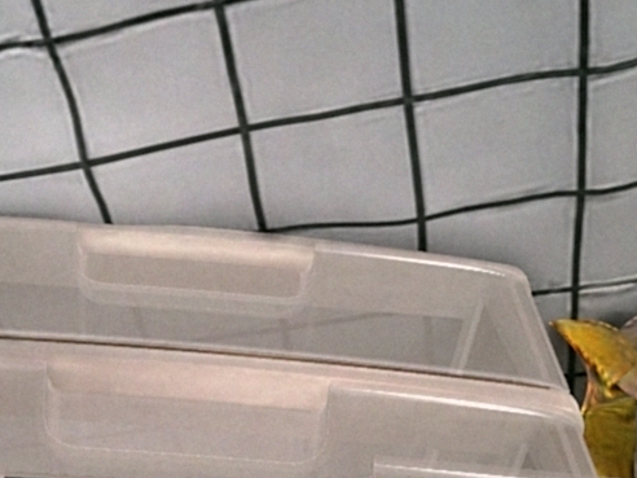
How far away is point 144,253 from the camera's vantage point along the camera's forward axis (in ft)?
1.00

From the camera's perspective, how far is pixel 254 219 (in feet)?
1.02

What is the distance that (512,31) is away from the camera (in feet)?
0.93

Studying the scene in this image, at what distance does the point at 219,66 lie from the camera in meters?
0.28

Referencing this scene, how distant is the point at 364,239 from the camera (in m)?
0.32

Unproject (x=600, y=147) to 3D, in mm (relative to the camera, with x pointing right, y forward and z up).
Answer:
(80, 300, 26)

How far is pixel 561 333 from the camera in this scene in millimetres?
335

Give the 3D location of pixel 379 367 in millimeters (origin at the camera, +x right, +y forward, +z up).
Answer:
(16, 265, -35)

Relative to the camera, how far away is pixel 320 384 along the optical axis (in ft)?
0.85

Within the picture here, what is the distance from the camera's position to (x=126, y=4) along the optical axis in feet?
0.88

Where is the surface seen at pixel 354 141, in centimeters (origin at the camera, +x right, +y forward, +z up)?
(1.0, 29.6, 2.8)

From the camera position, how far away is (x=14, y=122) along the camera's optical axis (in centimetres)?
28.3
